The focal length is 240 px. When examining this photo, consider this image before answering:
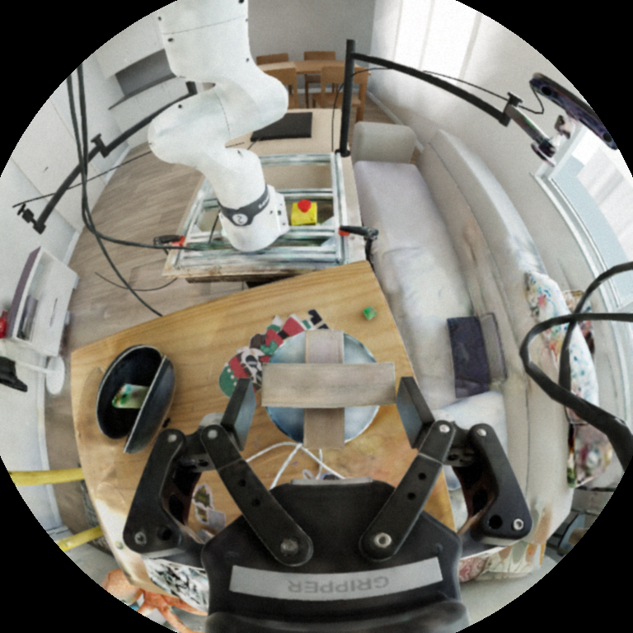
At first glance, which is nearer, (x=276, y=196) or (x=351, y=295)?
(x=351, y=295)

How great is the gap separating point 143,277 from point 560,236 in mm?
2720

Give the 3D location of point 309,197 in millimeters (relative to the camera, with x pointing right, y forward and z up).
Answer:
(-21, 669, 365)

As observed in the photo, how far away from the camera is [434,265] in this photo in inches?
40.31

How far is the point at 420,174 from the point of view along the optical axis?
4.242ft

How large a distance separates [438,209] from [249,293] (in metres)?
1.295

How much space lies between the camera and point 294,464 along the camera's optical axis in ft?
0.833

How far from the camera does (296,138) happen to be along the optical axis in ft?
2.808

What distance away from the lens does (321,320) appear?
12.60 inches

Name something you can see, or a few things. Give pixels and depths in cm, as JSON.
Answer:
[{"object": "black case", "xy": [137, 422], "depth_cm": 20.7}, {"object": "wooden block", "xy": [282, 389], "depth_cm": 12.5}, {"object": "white cable", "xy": [285, 464], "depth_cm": 18.0}]

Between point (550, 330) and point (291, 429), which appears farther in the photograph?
point (550, 330)

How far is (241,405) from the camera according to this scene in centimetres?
10.6

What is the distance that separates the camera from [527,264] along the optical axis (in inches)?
26.48

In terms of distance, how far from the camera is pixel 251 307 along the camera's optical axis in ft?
1.073

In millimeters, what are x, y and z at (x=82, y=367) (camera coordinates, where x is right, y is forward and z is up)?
(-444, 287, -96)

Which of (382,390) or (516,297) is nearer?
(382,390)

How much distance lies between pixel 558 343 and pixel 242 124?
102.7cm

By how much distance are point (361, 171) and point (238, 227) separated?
3.777 ft
